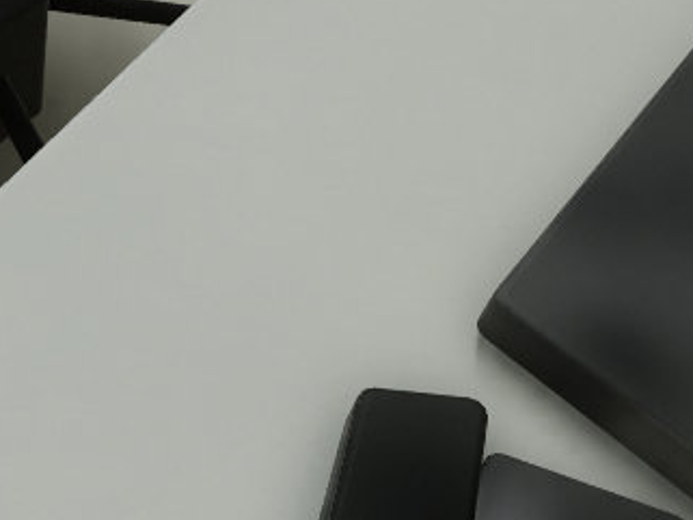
What is the depth value of the spot at x=601, y=408?
=> Around 23.3 centimeters
the camera and the spot at x=573, y=270 less than 10 centimeters apart?
=> Nope
Tell me how far into the scene the spot at x=612, y=290 sits, measured from the camera.
=> Around 24.7 centimeters
Give me the depth of the spot at x=655, y=376.
=> Around 23.3 centimeters
Please tell me the depth of the spot at x=378, y=514 as seen from the camera.
=> Around 19.4 centimeters
ok so the spot at x=622, y=238 and the spot at x=601, y=493, which one is further away from the camera in this shot
=> The spot at x=622, y=238
